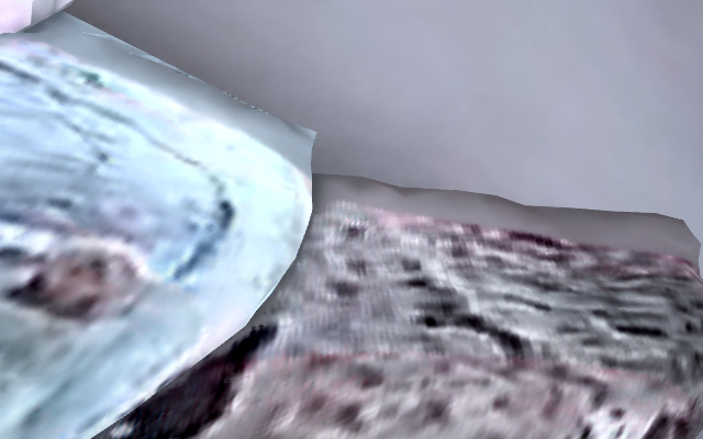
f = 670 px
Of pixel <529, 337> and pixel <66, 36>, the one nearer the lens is pixel <529, 337>.
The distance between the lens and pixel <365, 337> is 0.219 metres.
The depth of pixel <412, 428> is 0.199 metres.
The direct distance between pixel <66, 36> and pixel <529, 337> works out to 0.203 metres.
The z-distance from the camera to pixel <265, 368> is 0.214 metres.
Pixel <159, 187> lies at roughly 0.220 metres from the camera.
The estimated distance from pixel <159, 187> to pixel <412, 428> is 0.111 metres.
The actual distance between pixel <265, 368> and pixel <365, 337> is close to 0.034 metres.
